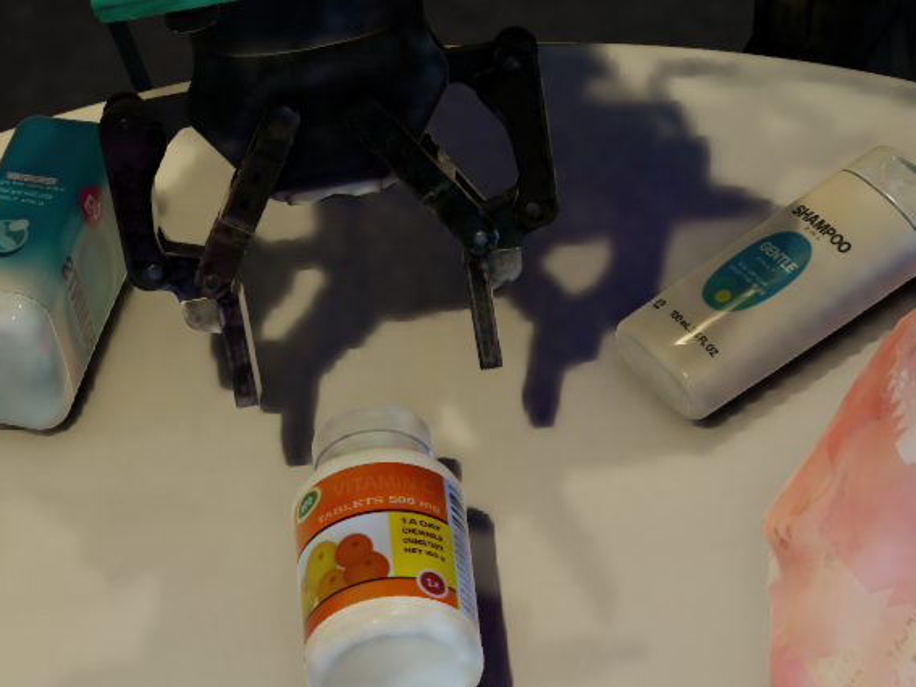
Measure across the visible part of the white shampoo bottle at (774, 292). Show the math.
True span ≈ 10.1 cm
Edge pixels: (644, 382), (897, 209)
Span in the image = √((897 - 644)² + (382 - 209)²) = 306 px
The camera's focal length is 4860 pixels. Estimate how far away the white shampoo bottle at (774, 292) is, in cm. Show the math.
Distance from the camera = focal length × true span / span in the image = 4860 × 10.1 / 306 = 160.4 cm
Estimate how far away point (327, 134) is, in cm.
153.8
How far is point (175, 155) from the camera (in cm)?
171.4
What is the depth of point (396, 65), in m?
1.531
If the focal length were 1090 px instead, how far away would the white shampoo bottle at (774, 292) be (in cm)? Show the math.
Distance from the camera = focal length × true span / span in the image = 1090 × 10.1 / 306 = 36.0 cm
